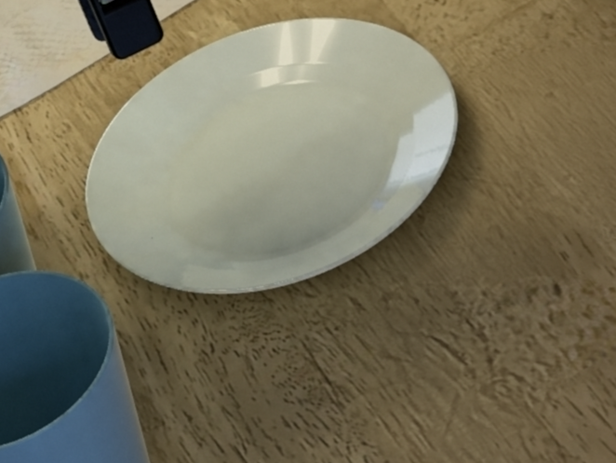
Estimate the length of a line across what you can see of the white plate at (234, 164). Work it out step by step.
True size ≈ 17.2 cm
Opposite edges: (94, 232), (449, 79)
Size in the image = sqrt((449 - 94)^2 + (232 - 79)^2) = 387 px
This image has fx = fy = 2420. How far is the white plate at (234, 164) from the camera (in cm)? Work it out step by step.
Depth = focal length * true size / size in the image = 2420 * 17.2 / 387 = 107.6 cm
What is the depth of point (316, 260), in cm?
103.0
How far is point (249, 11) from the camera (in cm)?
118.3
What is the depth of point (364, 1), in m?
1.160
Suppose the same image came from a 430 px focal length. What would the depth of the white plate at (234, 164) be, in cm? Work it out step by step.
Depth = focal length * true size / size in the image = 430 * 17.2 / 387 = 19.1 cm
